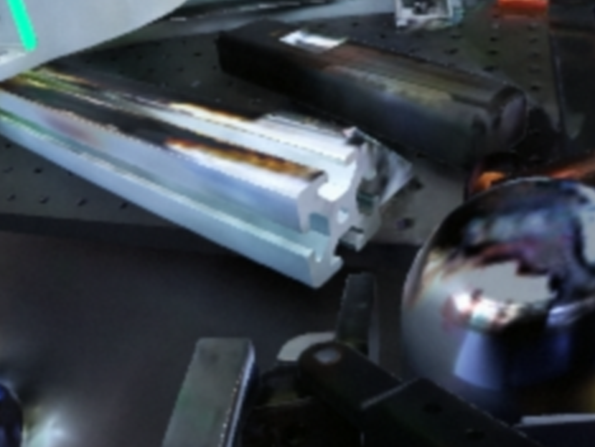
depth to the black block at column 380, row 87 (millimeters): 260
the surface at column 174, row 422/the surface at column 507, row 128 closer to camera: surface at column 174, row 422
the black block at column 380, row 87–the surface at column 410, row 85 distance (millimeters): 14
